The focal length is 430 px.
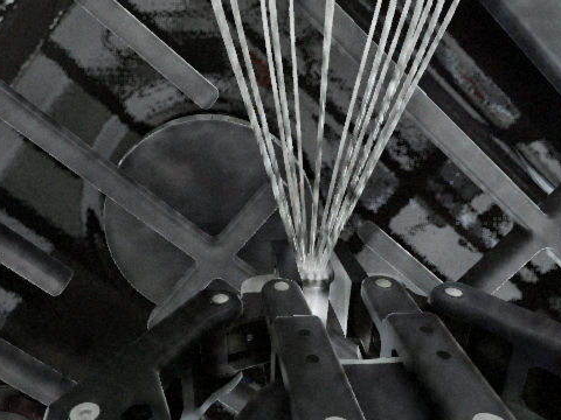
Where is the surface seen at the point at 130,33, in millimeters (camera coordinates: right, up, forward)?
(-53, 62, 147)

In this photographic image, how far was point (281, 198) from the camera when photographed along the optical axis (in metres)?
0.143

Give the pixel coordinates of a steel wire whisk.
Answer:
(312,275)

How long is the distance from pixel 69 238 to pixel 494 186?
8.44 inches

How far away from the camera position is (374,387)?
9.1cm

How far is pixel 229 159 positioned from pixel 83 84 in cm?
8.6

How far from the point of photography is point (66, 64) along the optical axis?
8.11 inches

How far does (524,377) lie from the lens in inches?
4.35

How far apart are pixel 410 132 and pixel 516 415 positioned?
6.97 inches

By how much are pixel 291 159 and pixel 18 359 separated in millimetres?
163

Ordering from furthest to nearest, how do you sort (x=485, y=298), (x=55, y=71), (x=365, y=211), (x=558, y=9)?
(x=365, y=211) → (x=55, y=71) → (x=558, y=9) → (x=485, y=298)

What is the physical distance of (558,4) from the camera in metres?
0.164

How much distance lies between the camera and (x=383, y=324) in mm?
109

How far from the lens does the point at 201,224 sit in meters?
0.208

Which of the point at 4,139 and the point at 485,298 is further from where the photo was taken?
the point at 4,139

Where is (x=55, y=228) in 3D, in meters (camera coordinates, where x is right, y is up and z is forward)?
(-0.126, -0.010, 0.231)

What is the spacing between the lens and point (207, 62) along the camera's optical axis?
0.214 meters

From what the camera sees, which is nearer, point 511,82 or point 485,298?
point 485,298
